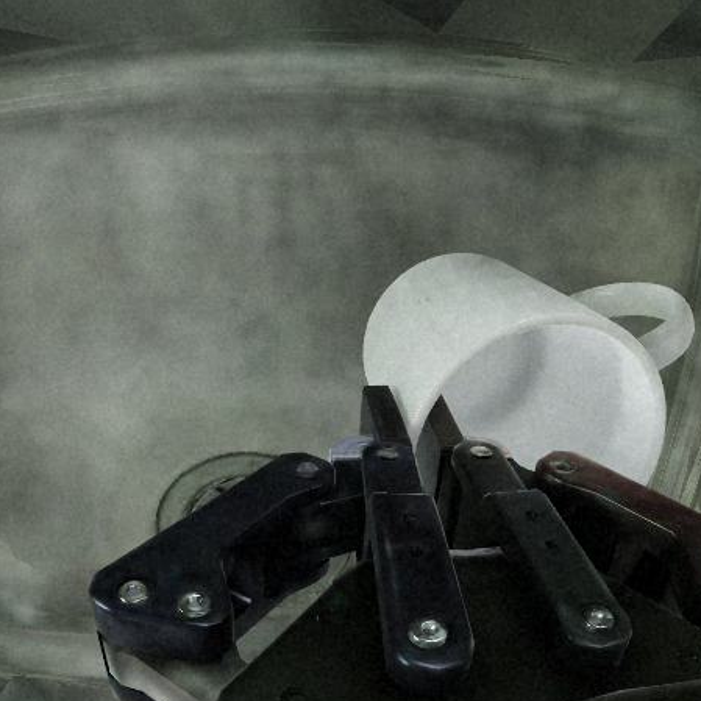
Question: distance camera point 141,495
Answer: 0.319 metres

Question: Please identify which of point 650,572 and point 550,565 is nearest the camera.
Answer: Point 550,565

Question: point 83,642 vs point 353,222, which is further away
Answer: Point 83,642

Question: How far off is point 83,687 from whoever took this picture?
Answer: 0.332 metres

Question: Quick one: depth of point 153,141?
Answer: 0.251 metres

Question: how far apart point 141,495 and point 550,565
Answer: 0.279 metres

